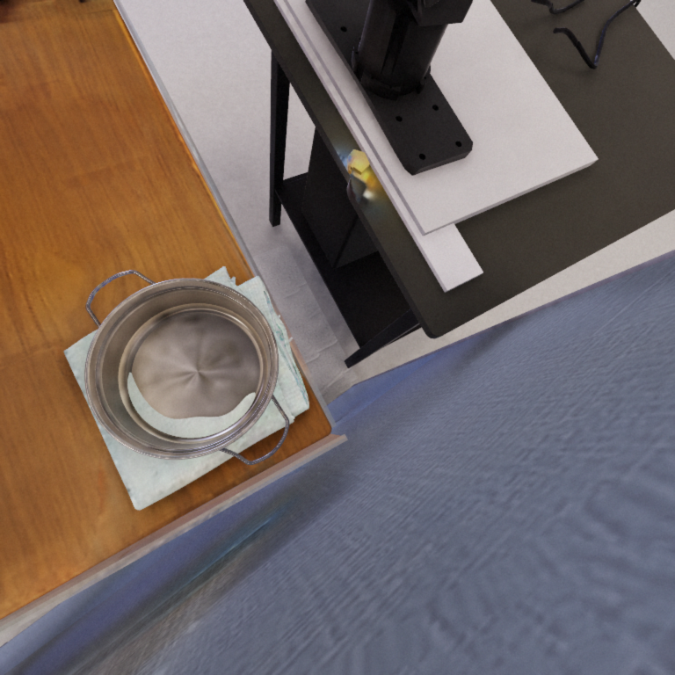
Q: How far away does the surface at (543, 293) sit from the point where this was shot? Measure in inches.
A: Around 45 inches
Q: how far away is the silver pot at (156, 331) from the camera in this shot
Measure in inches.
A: Around 9 inches
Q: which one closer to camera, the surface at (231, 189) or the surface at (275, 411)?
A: The surface at (275, 411)
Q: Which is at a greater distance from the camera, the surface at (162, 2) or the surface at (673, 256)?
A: The surface at (162, 2)
